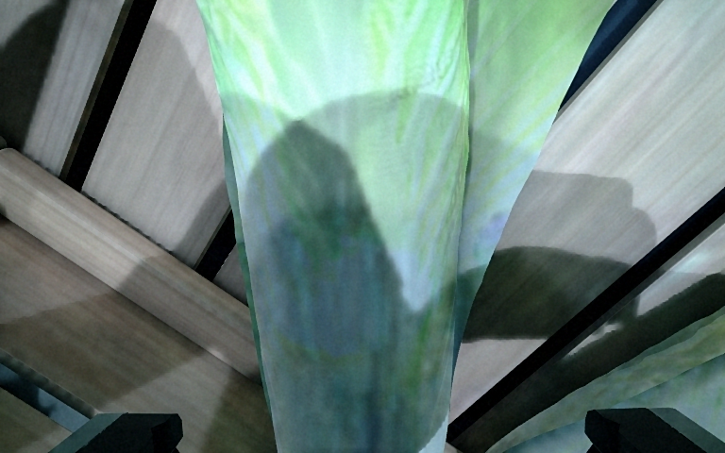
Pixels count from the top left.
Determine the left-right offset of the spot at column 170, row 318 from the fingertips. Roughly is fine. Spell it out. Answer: four inches to the left
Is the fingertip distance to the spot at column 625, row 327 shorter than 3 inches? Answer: nope
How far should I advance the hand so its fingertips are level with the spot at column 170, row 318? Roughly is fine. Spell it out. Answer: four inches
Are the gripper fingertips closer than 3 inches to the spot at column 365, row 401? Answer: yep
